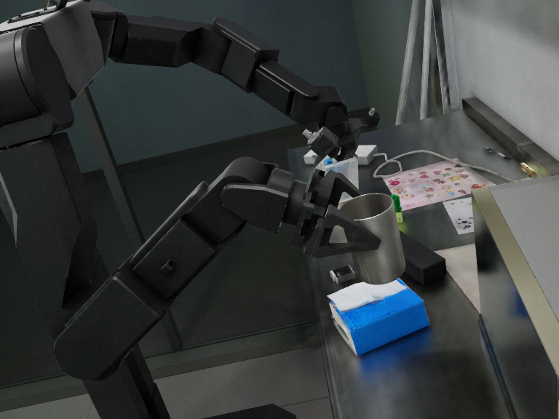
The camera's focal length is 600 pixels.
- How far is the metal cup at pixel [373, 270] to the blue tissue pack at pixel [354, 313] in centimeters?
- roughly 28 centimeters
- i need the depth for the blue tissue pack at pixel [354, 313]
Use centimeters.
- roughly 100 centimeters
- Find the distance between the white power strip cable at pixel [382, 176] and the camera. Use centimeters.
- roughly 156 centimeters
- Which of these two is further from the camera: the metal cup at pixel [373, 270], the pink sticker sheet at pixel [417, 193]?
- the pink sticker sheet
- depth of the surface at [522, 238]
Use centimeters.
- roughly 66 centimeters
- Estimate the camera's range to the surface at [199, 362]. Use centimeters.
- roughly 233 centimeters
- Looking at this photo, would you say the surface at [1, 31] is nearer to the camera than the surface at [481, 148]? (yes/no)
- yes
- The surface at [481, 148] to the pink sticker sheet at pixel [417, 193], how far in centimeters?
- roughly 28 centimeters
